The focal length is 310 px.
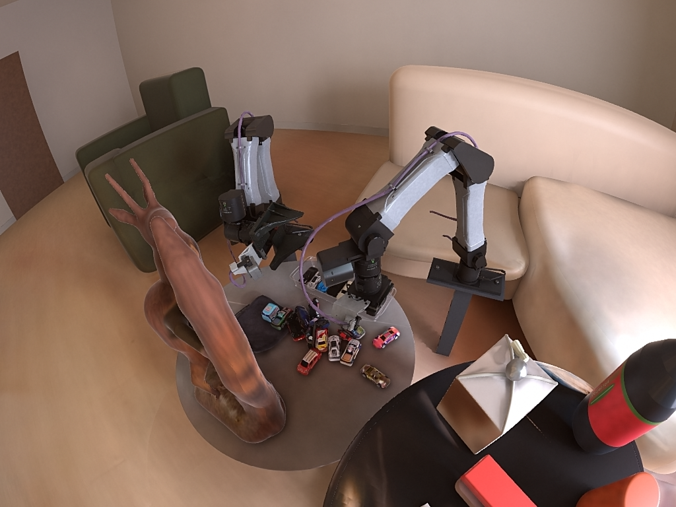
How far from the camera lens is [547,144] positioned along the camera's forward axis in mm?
1148

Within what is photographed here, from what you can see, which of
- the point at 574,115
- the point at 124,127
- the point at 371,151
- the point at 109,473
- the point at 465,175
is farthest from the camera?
the point at 371,151

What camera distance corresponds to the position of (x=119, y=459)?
763 millimetres

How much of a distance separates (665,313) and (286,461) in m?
1.176

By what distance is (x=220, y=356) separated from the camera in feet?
1.106

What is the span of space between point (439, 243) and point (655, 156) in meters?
1.226

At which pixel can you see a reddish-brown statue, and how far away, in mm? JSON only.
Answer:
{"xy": [206, 328], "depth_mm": 302}

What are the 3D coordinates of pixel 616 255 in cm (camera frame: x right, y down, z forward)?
(100.3, 0.8, 79.8)

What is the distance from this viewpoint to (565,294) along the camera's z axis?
79.0 centimetres

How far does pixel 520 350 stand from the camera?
0.318 metres

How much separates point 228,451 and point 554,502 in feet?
1.921

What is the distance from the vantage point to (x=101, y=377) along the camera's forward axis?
3.365 ft

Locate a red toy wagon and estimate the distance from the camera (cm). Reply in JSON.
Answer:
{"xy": [309, 361], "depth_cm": 64.9}

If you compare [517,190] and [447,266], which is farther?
[517,190]

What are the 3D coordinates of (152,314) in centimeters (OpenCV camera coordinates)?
(-28.0, 9.2, 40.4)

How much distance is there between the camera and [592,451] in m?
0.268

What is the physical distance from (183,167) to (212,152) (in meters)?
0.180

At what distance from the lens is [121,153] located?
111.2 centimetres

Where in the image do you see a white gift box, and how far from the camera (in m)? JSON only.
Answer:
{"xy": [481, 412], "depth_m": 0.290}

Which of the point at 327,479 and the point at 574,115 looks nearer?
the point at 327,479
